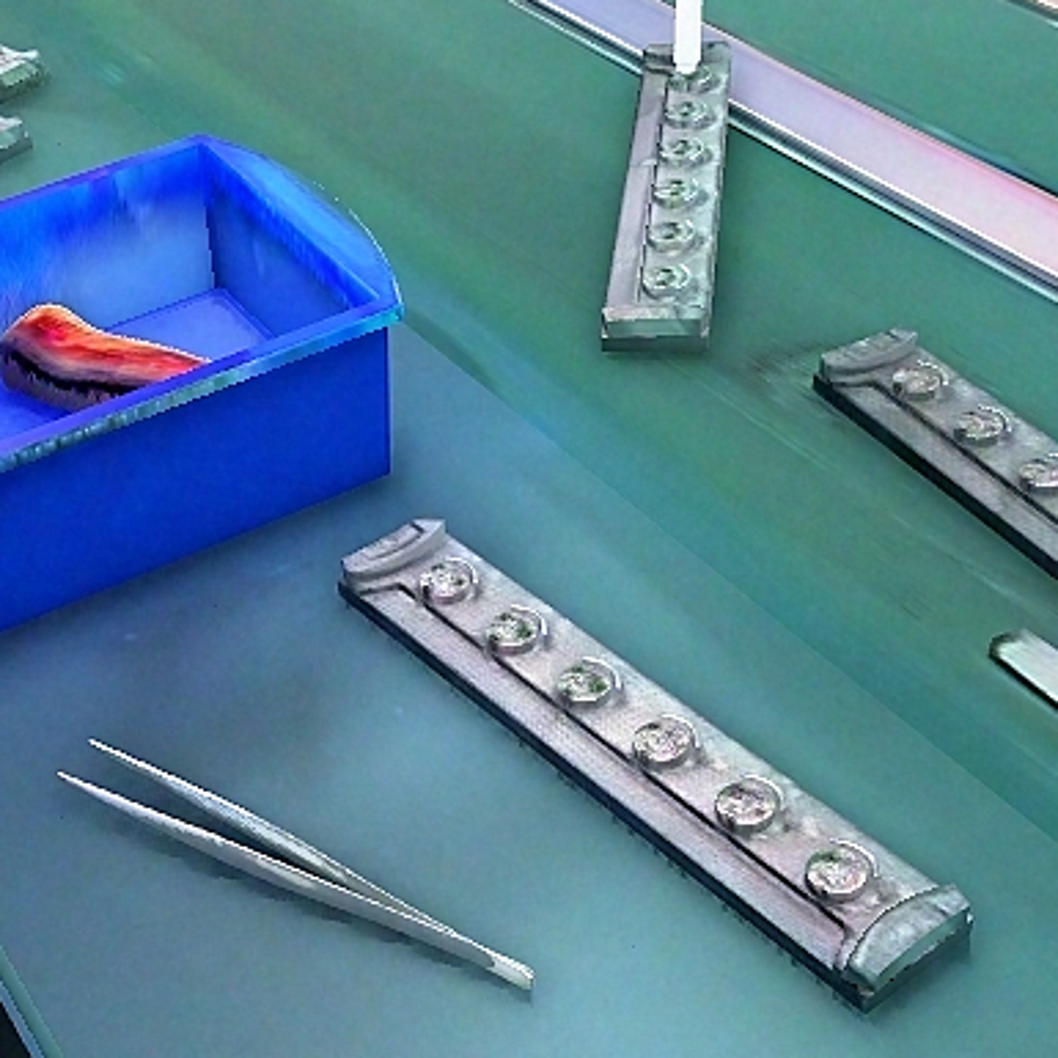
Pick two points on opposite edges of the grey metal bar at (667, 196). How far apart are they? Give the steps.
Physical size ~ 4.0 cm
Edges: (624, 192), (719, 201)
Size in pixels = sqrt((719 - 624)**2 + (201 - 192)**2) = 95 px
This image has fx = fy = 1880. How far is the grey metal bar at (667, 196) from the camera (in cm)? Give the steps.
Depth = focal length * physical size / size in pixels = 1880 * 4.0 / 95 = 79.2 cm
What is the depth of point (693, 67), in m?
0.811
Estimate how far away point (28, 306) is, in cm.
70.5
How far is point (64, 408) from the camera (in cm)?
68.5
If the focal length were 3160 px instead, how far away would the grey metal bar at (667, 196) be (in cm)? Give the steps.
Depth = focal length * physical size / size in pixels = 3160 * 4.0 / 95 = 133.1 cm
